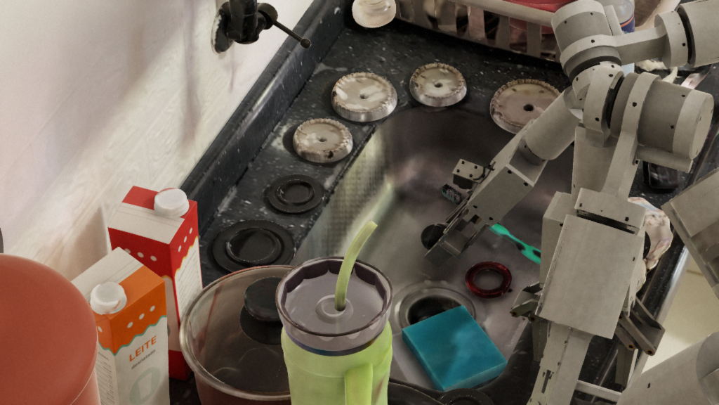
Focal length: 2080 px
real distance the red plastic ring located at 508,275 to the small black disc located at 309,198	1 foot
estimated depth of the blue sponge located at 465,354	8 feet
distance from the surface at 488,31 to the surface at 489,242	1 foot
